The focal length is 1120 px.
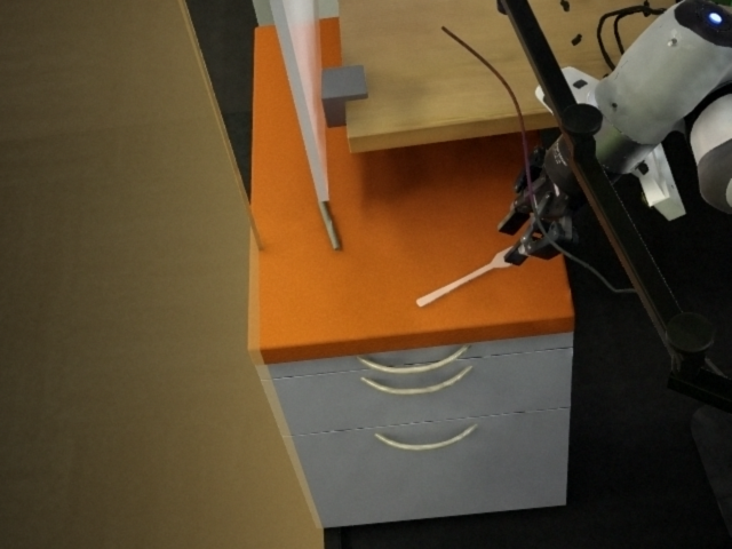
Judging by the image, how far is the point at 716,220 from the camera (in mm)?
2041

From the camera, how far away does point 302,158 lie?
4.905ft

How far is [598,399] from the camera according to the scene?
1.850 metres

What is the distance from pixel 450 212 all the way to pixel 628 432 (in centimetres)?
61.1

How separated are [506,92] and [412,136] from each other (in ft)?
0.400

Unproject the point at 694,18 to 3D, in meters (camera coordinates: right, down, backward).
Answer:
(0.305, -0.237, -1.036)

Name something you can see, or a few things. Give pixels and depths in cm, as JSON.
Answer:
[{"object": "flat utensil", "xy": [501, 262], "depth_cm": 134.7}]

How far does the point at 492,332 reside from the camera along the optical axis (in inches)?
51.69

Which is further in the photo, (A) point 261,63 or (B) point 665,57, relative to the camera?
(A) point 261,63

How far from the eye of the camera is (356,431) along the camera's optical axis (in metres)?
1.502

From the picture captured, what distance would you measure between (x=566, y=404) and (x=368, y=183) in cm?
38.9

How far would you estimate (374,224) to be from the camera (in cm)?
141.1

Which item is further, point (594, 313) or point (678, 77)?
point (594, 313)

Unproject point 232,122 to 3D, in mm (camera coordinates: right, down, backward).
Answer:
(-280, -319, -2349)

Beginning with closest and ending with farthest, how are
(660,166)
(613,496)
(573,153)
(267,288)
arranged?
(573,153), (660,166), (267,288), (613,496)

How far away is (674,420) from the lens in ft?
5.940

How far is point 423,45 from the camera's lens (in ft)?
4.493

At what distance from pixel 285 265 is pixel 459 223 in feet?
0.731
